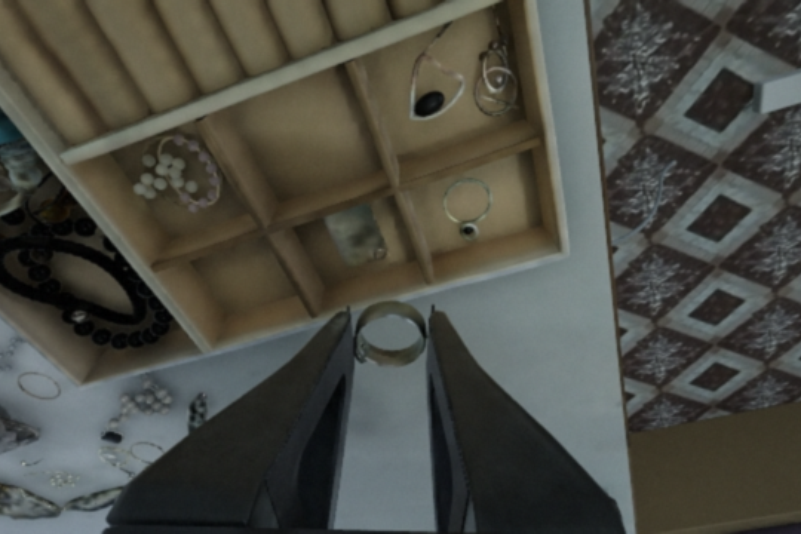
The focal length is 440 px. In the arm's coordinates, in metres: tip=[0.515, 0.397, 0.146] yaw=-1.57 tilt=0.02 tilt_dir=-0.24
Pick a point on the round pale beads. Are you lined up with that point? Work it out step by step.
Round pale beads: at (152, 193)
Going straight down, the gripper lands at: (394, 239)
Error right in the picture ≈ -0.085 m
Error up in the picture ≈ 0.023 m
Picture right, in the arm's axes = (cos(yaw), sin(yaw)) = (cos(-1.57), sin(-1.57)) = (0.001, -1.000)
Picture up, in the arm's axes = (-sin(yaw), cos(yaw)) = (1.000, 0.001)
Move = error right × picture right + error up × picture up = -0.085 × (0.001, -1.000) + 0.023 × (1.000, 0.001) = (0.023, 0.085) m
Goal = tip + move = (0.515, 0.397) + (0.023, 0.085) = (0.538, 0.482) m
Distance to move = √(0.023² + 0.085²) = 0.088 m
Lined up (within 0.02 m)? 0.088 ≥ 0.02, so no
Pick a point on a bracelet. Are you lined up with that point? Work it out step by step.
Bracelet: at (51, 206)
Going straight down, the gripper lands at: (394, 239)
Error right in the picture ≈ -0.122 m
Error up in the picture ≈ 0.018 m
Picture right, in the arm's axes = (cos(yaw), sin(yaw)) = (cos(-1.57), sin(-1.57)) = (0.001, -1.000)
Picture up, in the arm's axes = (-sin(yaw), cos(yaw)) = (1.000, 0.001)
Move = error right × picture right + error up × picture up = -0.122 × (0.001, -1.000) + 0.018 × (1.000, 0.001) = (0.018, 0.122) m
Goal = tip + move = (0.515, 0.397) + (0.018, 0.122) = (0.533, 0.519) m
Distance to move = √(0.018² + 0.122²) = 0.123 m
Lined up (within 0.02 m)? 0.123 ≥ 0.02, so no
